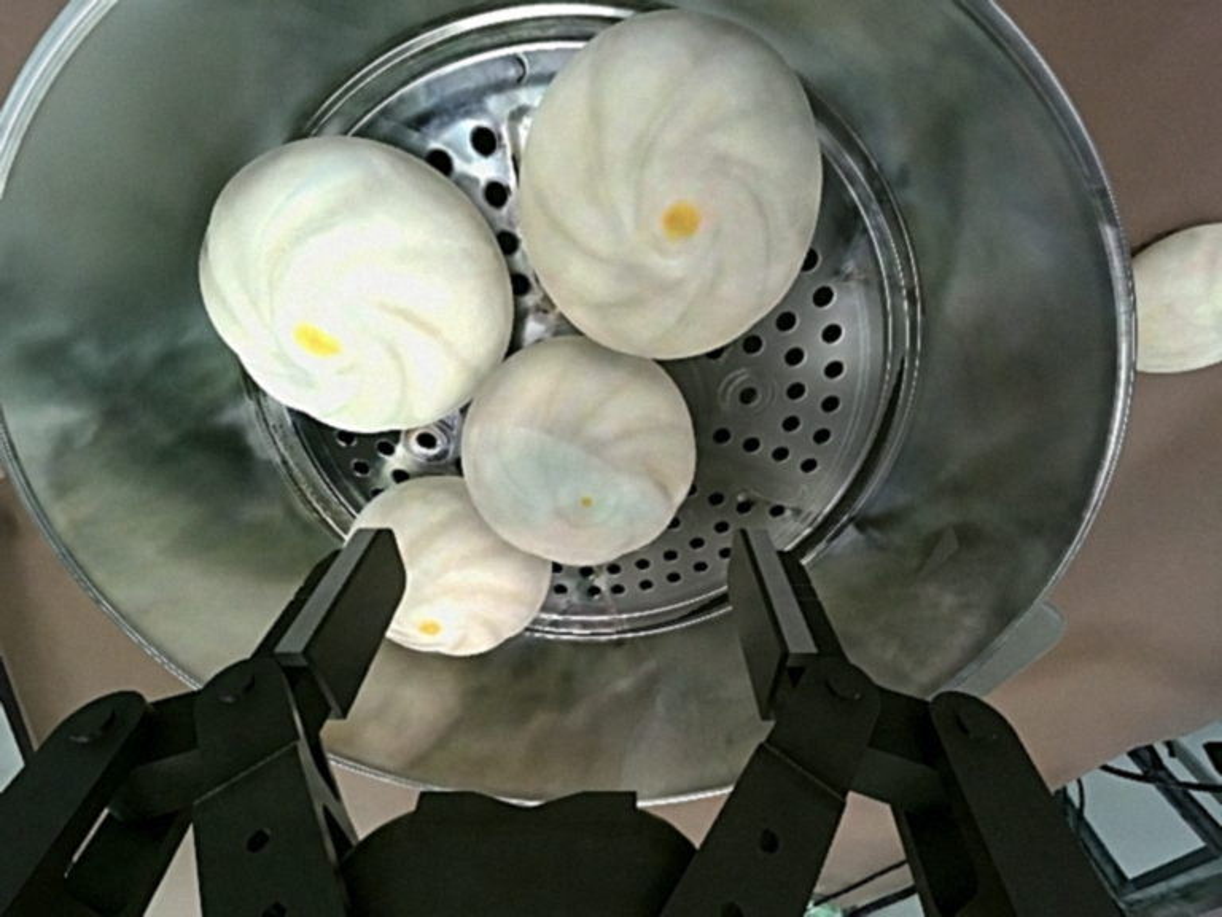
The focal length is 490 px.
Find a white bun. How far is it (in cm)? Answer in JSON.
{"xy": [702, 210], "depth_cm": 10.5}
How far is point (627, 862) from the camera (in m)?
0.062
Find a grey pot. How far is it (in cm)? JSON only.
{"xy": [860, 479], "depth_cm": 19.8}
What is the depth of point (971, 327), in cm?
13.4
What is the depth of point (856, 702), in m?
0.079
